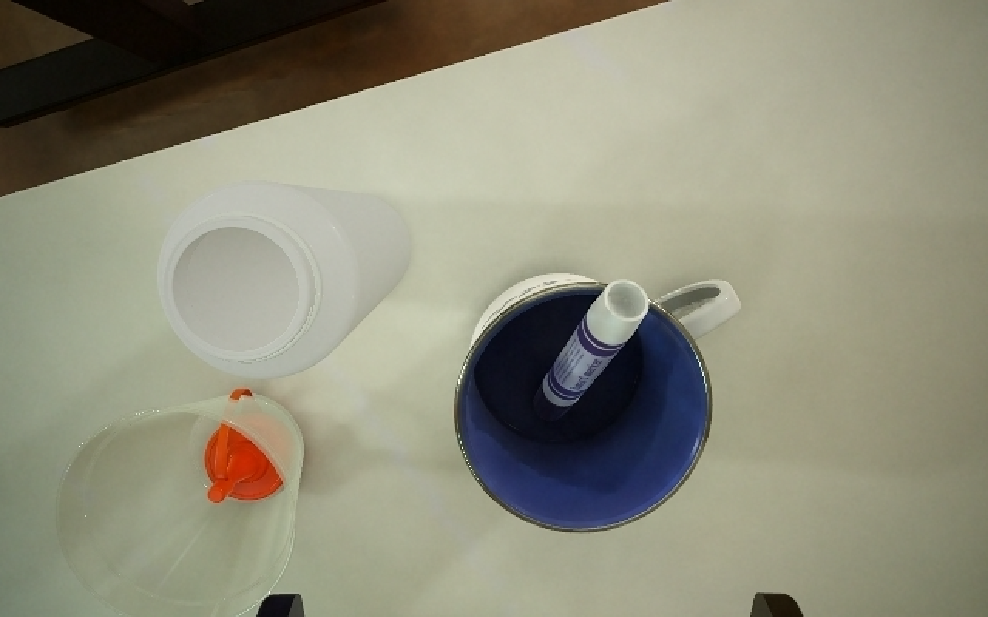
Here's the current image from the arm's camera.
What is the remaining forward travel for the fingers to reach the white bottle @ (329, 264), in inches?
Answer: ~2.2 in
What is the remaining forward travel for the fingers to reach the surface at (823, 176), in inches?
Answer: ~8.5 in
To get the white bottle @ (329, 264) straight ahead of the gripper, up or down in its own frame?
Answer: up
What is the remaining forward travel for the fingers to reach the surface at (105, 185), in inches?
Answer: ~8.1 in
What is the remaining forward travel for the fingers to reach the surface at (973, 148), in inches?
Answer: ~8.7 in
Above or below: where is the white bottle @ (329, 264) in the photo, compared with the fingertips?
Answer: above
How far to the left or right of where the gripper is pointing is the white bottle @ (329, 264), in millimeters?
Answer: left 49 mm
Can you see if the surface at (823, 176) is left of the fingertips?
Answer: no
